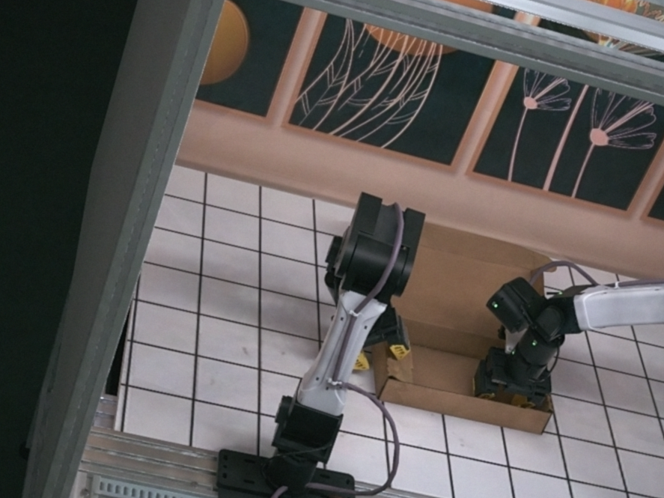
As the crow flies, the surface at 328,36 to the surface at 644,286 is seventy-six centimetres.
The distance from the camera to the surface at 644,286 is two hundred twenty-four centimetres.
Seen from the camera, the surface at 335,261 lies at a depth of two hundred twenty-seven centimetres.
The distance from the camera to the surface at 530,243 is two hundred ninety-five centimetres.
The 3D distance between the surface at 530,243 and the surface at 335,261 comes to seventy-eight centimetres.
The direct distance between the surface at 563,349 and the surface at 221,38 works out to seventy-nine centimetres.
